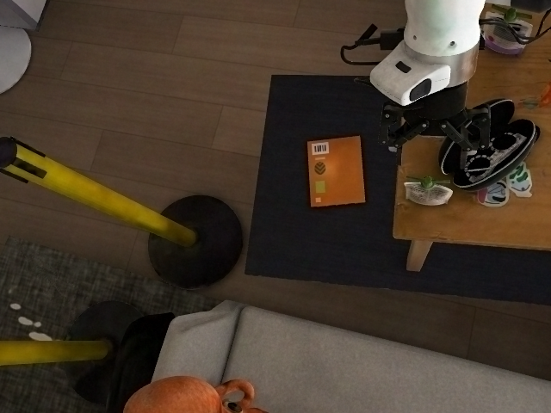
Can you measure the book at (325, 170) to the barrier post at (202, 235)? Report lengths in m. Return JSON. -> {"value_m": 0.60}
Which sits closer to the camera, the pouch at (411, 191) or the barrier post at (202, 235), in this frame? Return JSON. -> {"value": "pouch"}
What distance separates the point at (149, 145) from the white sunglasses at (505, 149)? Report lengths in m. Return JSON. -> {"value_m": 1.54}
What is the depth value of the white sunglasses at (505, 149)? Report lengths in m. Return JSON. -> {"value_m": 0.95}
